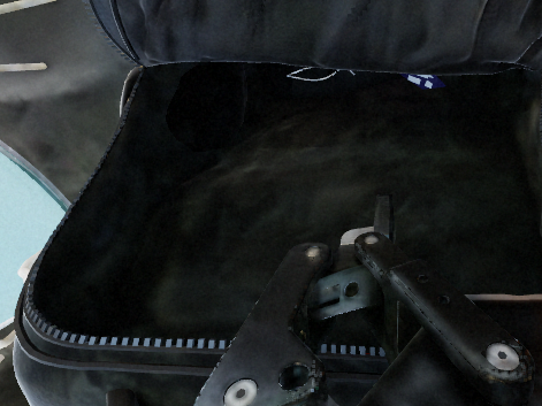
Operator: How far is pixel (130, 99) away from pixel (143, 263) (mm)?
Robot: Going straight from pixel (130, 99) to pixel (143, 263) covers 103 millimetres.
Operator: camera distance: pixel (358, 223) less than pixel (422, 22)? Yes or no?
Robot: No.
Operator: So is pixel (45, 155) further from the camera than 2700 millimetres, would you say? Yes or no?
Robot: No.
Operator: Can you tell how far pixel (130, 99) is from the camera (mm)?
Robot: The camera sees pixel (130, 99) at a depth of 262 millimetres.
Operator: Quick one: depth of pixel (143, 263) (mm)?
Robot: Measured from the camera, pixel (143, 263) is 264 millimetres away.
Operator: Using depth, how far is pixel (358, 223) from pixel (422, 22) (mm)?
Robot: The vector from pixel (358, 223) to pixel (422, 22) has a length of 148 millimetres.
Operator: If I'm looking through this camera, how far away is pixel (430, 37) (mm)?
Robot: In this image, the depth of pixel (430, 37) is roughly 199 millimetres.
